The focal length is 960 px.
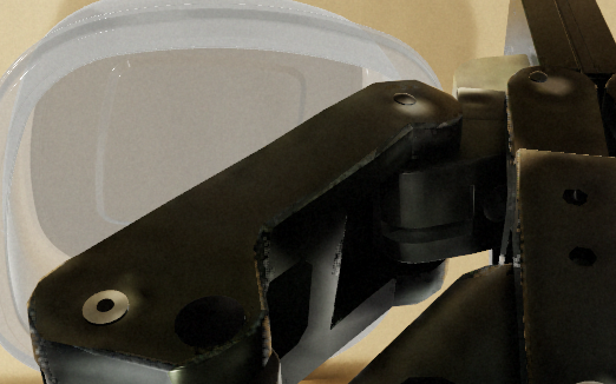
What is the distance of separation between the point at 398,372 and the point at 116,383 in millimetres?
25

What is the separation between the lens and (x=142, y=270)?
0.310 feet

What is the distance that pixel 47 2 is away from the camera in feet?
1.11

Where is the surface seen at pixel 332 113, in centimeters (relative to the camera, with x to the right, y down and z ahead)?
(0.3, -1.0, 11.6)

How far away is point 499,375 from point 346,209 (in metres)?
0.03

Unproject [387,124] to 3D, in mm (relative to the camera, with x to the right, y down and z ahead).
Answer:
(10, -8, 114)

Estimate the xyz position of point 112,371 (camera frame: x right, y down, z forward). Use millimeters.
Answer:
(-17, 16, 87)

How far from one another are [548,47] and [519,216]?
0.05 meters

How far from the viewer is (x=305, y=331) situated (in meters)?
0.11

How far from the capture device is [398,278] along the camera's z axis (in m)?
0.13

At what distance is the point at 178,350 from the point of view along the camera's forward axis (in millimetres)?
86

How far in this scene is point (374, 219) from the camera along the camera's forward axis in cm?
12.5

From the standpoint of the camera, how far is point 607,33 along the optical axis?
0.14 m

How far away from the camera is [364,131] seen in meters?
0.11

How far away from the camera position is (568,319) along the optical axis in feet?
0.27
